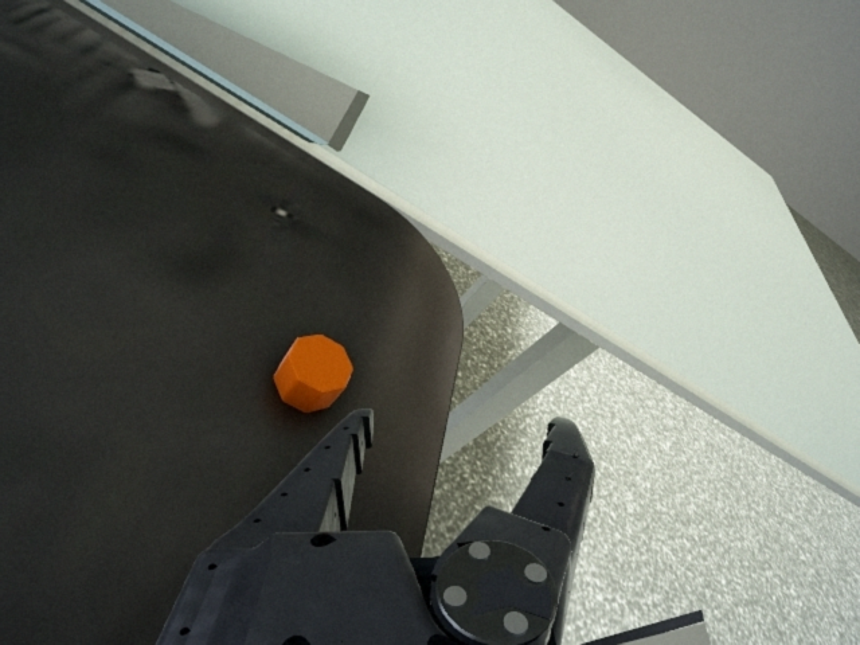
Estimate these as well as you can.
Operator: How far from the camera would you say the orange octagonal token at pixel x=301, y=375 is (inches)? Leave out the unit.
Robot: 9.4
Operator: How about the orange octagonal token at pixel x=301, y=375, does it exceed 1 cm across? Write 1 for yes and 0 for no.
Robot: 1
